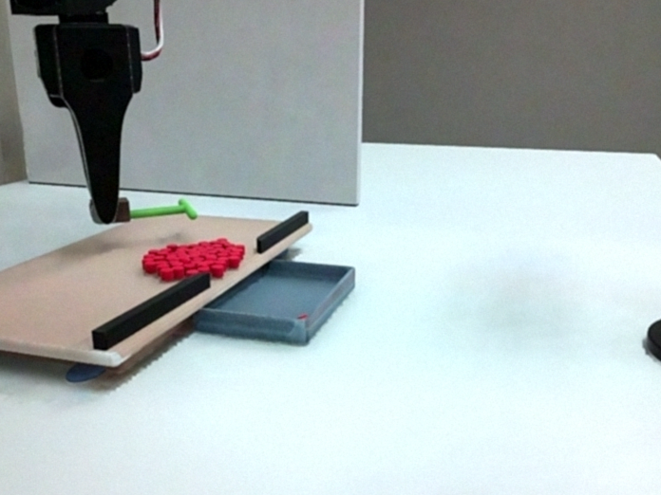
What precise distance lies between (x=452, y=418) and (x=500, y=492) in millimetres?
44

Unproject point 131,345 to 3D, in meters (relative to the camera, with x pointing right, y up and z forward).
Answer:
(-0.074, -0.037, 0.261)

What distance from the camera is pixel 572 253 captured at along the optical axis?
44.6 cm

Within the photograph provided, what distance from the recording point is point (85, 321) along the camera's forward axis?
0.281m

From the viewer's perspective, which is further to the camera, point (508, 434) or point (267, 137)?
point (267, 137)

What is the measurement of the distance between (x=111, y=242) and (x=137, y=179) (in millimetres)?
251

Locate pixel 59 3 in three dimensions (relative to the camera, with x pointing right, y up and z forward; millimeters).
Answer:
(-121, 109, 320)

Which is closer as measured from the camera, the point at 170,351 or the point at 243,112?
the point at 170,351

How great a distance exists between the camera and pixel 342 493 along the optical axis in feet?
0.652

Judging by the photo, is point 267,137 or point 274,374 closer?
point 274,374

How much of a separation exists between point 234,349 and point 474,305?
12.6 cm

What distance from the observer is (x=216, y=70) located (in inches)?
23.26

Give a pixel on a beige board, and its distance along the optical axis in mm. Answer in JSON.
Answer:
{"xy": [74, 308], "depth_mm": 296}

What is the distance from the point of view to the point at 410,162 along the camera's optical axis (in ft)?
2.689

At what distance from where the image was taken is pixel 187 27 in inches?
23.22

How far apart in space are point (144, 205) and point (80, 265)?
235mm

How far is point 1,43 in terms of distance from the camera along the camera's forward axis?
27.47 inches

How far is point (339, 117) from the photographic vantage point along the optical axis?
0.567 metres
